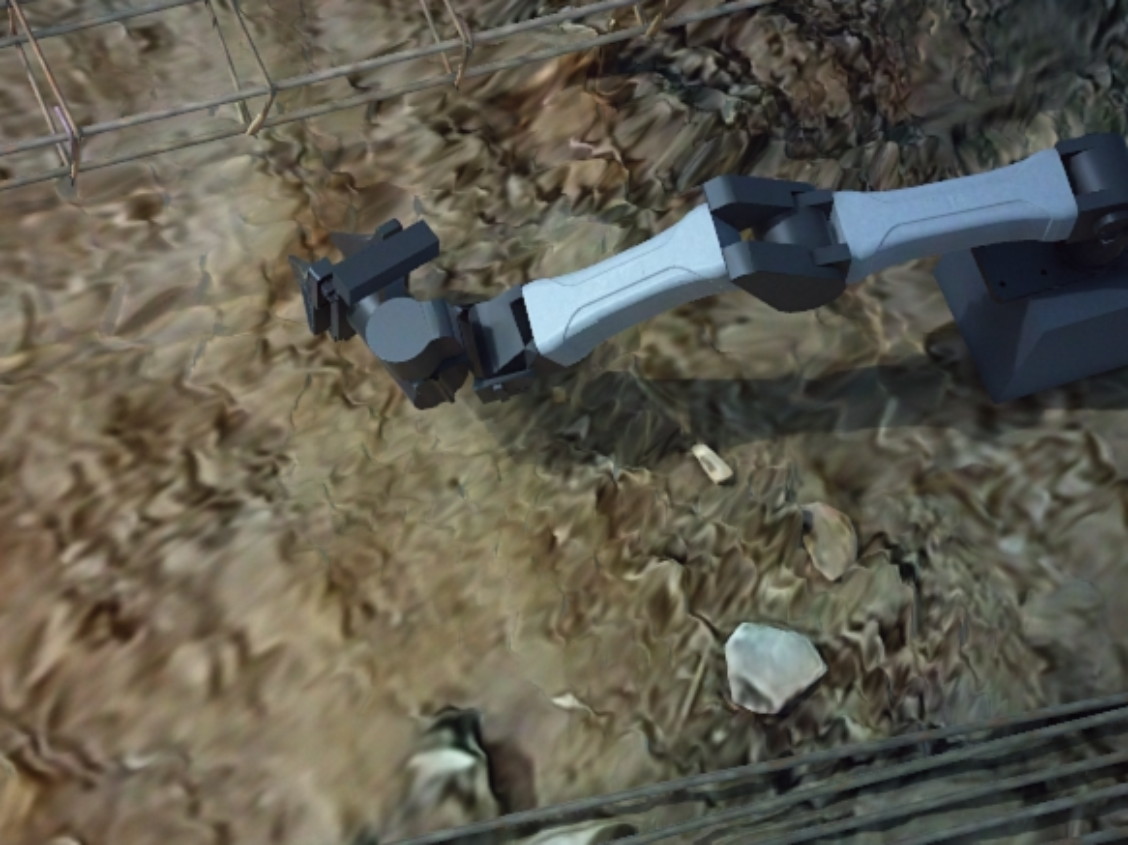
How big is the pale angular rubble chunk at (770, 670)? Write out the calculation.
True size ≈ 7.9 cm
Endpoints: (735, 630), (794, 698)
Apparent size = √((794 - 735)² + (698 - 630)²) = 90 px
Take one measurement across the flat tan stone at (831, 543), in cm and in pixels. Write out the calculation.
True size ≈ 6.9 cm
Endpoints: (815, 503), (843, 574)
Apparent size = √((843 - 815)² + (574 - 503)²) = 76 px
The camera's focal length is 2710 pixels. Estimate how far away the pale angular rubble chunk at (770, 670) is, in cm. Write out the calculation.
Depth = focal length × true size / apparent size = 2710 × 7.9 / 90 = 237.9 cm
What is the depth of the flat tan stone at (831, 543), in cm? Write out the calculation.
Depth = focal length × true size / apparent size = 2710 × 6.9 / 76 = 246.0 cm
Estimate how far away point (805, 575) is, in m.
2.392
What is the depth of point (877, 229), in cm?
221.7
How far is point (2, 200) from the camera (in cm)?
244.5
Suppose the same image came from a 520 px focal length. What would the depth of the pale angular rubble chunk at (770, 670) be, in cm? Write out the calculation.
Depth = focal length × true size / apparent size = 520 × 7.9 / 90 = 45.6 cm
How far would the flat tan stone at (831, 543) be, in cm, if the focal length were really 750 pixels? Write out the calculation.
Depth = focal length × true size / apparent size = 750 × 6.9 / 76 = 68.1 cm
